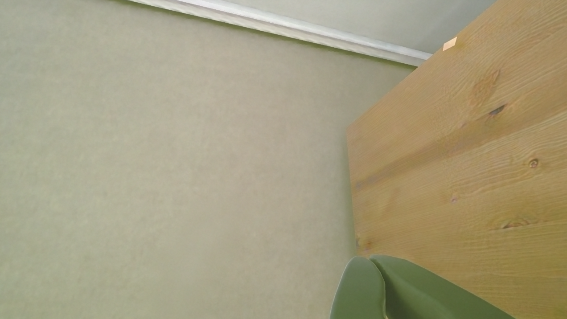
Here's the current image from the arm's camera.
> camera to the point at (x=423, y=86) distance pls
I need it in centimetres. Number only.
53.4
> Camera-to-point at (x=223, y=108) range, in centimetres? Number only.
76.0
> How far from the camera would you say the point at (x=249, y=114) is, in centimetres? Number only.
77.8
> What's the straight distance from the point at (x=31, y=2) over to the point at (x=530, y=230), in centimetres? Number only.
95.5
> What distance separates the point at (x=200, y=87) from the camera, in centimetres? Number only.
76.3
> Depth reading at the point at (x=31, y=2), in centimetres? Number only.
70.9
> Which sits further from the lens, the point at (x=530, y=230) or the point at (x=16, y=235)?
point at (x=16, y=235)
